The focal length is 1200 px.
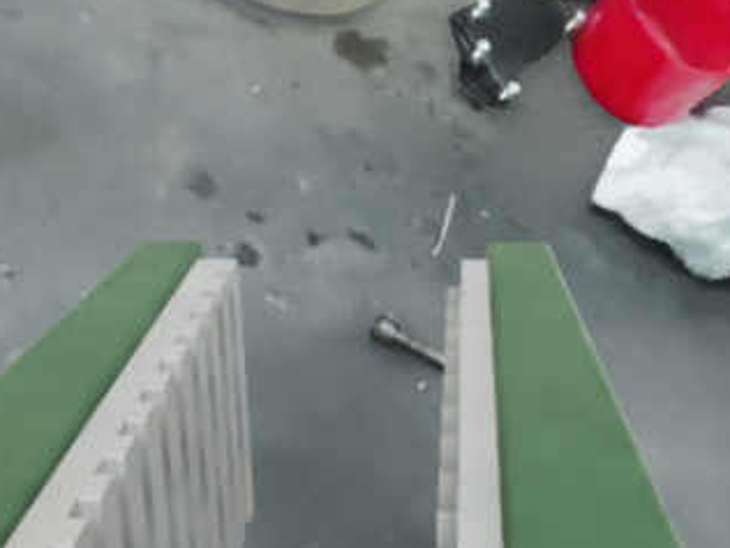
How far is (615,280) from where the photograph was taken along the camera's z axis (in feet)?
1.24

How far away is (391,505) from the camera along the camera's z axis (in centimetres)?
31.8

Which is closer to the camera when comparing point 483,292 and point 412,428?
point 483,292

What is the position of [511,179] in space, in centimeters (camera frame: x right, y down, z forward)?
(4.7, -3.0, 37.9)

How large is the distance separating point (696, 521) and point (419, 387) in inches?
3.78

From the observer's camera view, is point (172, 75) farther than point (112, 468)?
Yes

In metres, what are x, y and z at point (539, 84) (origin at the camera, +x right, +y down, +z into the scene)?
(0.059, -0.064, 0.400)

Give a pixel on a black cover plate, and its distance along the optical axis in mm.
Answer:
(497, 31), 397 mm

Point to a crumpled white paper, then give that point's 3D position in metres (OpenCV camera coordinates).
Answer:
(717, 209), at (0.108, -0.020, 0.361)

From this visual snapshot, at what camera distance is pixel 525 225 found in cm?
37.4

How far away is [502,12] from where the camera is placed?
1.317 ft

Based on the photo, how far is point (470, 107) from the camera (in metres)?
0.38

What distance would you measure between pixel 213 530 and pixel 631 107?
1.111 feet

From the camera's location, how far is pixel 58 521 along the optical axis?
0.06 m

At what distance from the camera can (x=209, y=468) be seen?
3.24 inches

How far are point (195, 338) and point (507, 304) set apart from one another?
0.02 meters

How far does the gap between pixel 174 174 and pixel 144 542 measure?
274mm

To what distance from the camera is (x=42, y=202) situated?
316mm

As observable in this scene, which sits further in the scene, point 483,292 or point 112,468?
point 483,292
